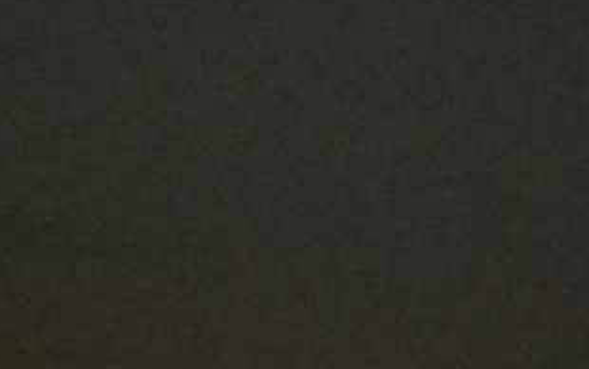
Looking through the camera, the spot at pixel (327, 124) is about 40.9 centimetres away.
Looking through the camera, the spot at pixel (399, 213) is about 42.7 centimetres away.
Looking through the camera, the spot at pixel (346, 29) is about 38.8 centimetres away.
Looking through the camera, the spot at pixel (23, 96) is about 41.9 centimetres away.
